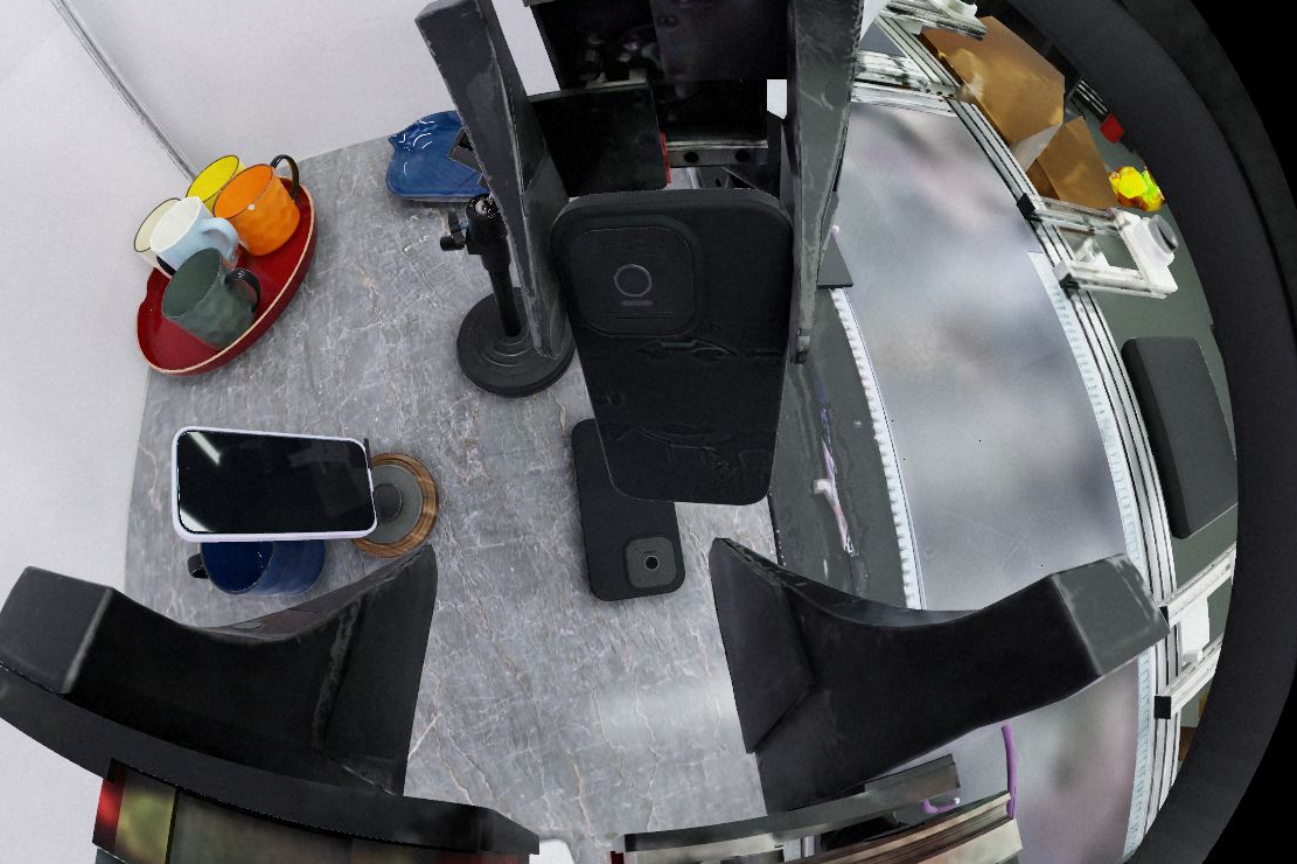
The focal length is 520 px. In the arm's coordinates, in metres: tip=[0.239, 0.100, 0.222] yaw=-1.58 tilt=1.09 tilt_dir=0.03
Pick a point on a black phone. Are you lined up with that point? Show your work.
Black phone: pixel (703, 420)
Spot straight below the gripper: (598, 582)
Offset right in the picture ≈ 0.050 m
Offset up in the picture ≈ 0.049 m
Picture right, in the arm's axes = (cos(yaw), sin(yaw)) = (cos(-1.58), sin(-1.58)) = (-0.009, -1.000)
Picture up, in the arm's axes = (-sin(yaw), cos(yaw)) = (1.000, -0.009)
Move = offset right × picture right + offset up × picture up = 0.050 × (-0.009, -1.000) + 0.049 × (1.000, -0.009) = (0.049, -0.050) m
Target = tip + move = (0.239, 0.100) + (0.049, -0.050) = (0.288, 0.050) m
Length of the move = √(0.049² + (-0.050)²) = 0.070 m
Lined up (within 0.02 m)? 0.070 ≥ 0.02, so no
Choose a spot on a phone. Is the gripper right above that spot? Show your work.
Phone: pixel (284, 488)
Spot straight below the gripper: (598, 582)
Offset right in the picture ≈ -0.205 m
Offset up in the picture ≈ 0.053 m
Picture right, in the arm's axes = (cos(yaw), sin(yaw)) = (cos(-1.58), sin(-1.58)) = (-0.009, -1.000)
Picture up, in the arm's axes = (-sin(yaw), cos(yaw)) = (1.000, -0.009)
Move = offset right × picture right + offset up × picture up = -0.205 × (-0.009, -1.000) + 0.053 × (1.000, -0.009) = (0.055, 0.205) m
Target = tip + move = (0.239, 0.100) + (0.055, 0.205) = (0.294, 0.305) m
Length of the move = √(0.055² + 0.205²) = 0.212 m
Lined up (within 0.02 m)? 0.212 ≥ 0.02, so no
